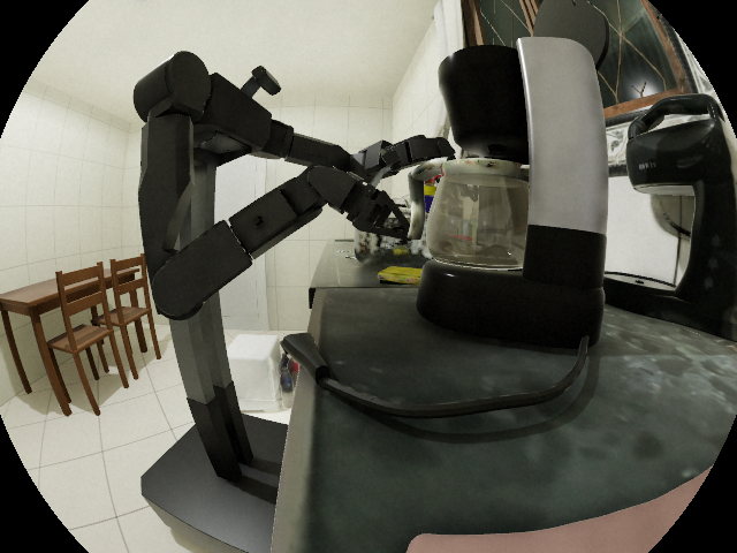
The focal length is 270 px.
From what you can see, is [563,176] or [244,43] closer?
[563,176]

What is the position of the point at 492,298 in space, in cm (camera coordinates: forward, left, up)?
(18.0, -8.9, -1.6)

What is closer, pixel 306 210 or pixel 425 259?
pixel 306 210

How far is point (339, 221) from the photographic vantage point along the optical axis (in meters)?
2.56

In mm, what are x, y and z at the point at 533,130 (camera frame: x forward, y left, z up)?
(152, -120, 106)

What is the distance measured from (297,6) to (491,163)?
1802 millimetres

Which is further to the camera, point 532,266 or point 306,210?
point 306,210

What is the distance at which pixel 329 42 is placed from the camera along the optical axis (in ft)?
4.66

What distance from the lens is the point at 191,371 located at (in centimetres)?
56.7

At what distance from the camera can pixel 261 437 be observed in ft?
2.94

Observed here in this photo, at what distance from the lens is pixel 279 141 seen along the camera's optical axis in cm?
68.8

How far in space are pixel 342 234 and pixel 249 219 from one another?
7.213ft

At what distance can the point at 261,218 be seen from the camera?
1.353 feet

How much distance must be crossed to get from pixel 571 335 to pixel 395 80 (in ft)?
8.50

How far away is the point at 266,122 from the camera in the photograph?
0.61m

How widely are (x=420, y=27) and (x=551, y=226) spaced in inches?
75.95

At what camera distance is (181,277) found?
1.097 ft
